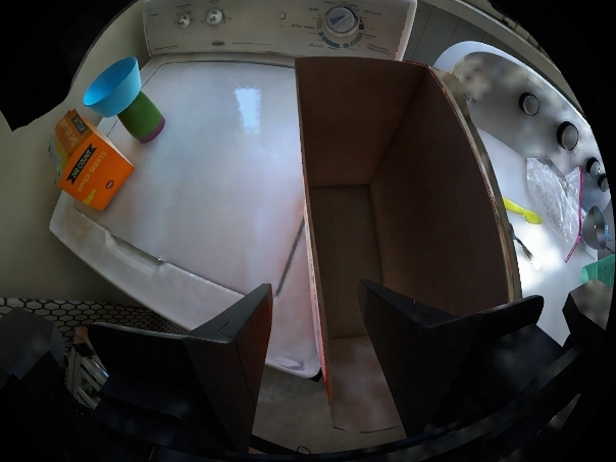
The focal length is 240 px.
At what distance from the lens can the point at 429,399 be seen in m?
0.05

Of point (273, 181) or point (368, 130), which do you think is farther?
point (273, 181)

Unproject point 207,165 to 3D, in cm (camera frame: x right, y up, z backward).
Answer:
(-16.2, 10.6, -34.7)

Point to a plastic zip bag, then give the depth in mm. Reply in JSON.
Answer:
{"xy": [557, 201], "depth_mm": 308}

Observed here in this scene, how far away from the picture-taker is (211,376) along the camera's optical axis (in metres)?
0.04

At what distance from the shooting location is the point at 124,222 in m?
0.33

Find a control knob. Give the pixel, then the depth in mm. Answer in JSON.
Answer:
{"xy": [527, 104], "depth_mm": 285}

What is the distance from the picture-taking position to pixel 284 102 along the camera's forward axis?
15.05 inches

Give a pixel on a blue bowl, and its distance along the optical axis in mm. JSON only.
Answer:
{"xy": [115, 82], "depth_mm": 268}

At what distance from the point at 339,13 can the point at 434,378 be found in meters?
0.52

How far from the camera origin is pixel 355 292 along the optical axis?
29.9 cm

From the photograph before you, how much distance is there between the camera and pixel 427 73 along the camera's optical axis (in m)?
0.14

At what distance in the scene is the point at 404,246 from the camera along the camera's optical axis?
9.02 inches

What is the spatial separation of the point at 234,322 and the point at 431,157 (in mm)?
173

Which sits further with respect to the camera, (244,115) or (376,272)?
(244,115)

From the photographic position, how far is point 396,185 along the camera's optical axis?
0.774 feet

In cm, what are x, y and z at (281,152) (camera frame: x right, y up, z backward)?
(-4.0, 12.3, -35.4)

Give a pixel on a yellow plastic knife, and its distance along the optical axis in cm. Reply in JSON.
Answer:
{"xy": [526, 213], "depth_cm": 33.5}

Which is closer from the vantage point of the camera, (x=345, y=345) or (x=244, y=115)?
(x=345, y=345)

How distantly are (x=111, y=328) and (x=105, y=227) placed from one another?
1.463ft

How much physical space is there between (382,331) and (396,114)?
19.0 centimetres
